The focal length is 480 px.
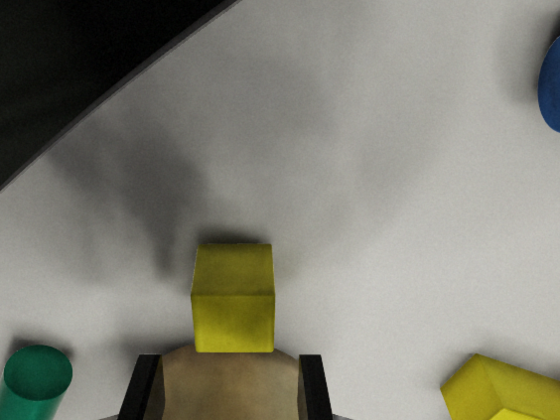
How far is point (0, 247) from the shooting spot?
187 mm

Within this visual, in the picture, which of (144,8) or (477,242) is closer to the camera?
(477,242)

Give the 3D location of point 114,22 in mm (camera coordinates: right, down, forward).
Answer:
(-278, -315, 792)

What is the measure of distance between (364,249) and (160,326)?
0.320ft

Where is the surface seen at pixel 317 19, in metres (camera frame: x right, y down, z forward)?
(0.011, -0.058, 0.147)

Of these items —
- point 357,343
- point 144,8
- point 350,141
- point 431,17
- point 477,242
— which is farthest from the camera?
point 144,8

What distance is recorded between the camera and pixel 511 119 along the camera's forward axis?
0.554 feet

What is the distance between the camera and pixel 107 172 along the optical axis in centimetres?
17.1

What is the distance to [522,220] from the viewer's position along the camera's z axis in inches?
7.59

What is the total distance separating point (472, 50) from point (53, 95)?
0.859m

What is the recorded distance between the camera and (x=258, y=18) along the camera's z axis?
146mm

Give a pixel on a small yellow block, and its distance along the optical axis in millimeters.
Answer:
(216, 308), 169 millimeters

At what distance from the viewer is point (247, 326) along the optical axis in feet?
0.573

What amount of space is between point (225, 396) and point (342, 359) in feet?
0.209

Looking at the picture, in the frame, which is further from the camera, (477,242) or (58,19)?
(58,19)

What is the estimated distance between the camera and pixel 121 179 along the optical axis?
0.173 meters

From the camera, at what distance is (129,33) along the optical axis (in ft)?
2.636

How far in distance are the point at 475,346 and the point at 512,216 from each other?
0.073m

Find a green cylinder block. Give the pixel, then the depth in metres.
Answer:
[33,401], 0.197 metres

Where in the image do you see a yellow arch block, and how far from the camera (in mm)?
(551, 409), 225 mm
